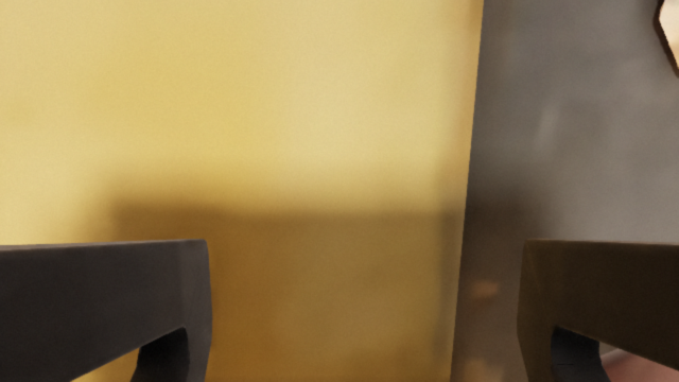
How much do the fingers need to go left or right to get in line with the surface at (291, 92)?
Answer: left 0.012 meters
What is the depth gap between the gripper fingertips and the surface at (375, 339), along the approach direction only?
[A] 0.050 meters
[B] 0.028 meters
Answer: [A]
How far must I translate sideways so my jaws align with the surface at (375, 339)?
Answer: right 0.004 meters
Guess how far the surface at (291, 92) is from the lens.
[A] 0.127 meters
[B] 0.081 meters
Answer: [A]
Which way and how far, horizontally and vertically, to line the fingers up with the surface at (371, 75)?
[A] right 0.003 meters / up 0.022 meters
[B] right 0.003 meters / down 0.022 meters
Answer: [A]
Homework: given the wrist camera view, must the robot's hand move up or down to point directly at the surface at (291, 92)?
[A] down
[B] up
Answer: [B]
